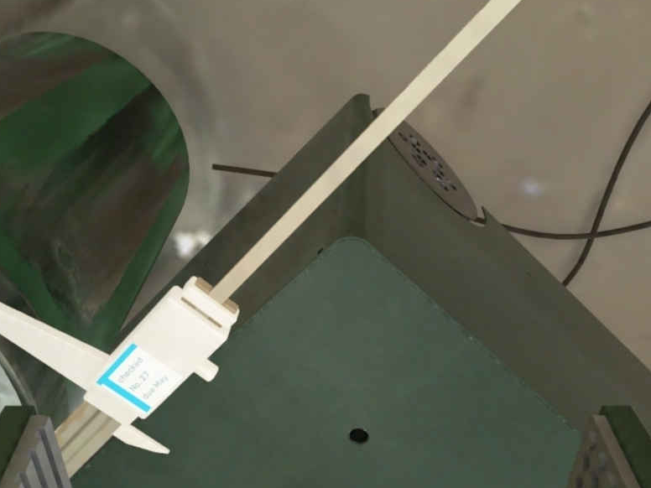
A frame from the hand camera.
(1) Can you tell how far the spot at pixel (x=473, y=423) is from the camera?
Solution: Approximately 38.1 centimetres.
(2) Tell me whether the spot at pixel (x=123, y=231) is closer to the camera than the spot at pixel (x=154, y=171). Reply YES or NO.
Solution: YES.
(3) Work out which of the spot at pixel (x=485, y=439) and the spot at pixel (x=597, y=455) is closer to the camera.
Solution: The spot at pixel (x=597, y=455).
(4) Say whether the spot at pixel (x=264, y=471) sits closer to the lens than the spot at pixel (x=23, y=413) does. Reply YES or NO.
Solution: NO.
(5) Can you measure the spot at pixel (x=123, y=231) to the spot at pixel (x=485, y=439)?
Solution: Approximately 28.3 centimetres.
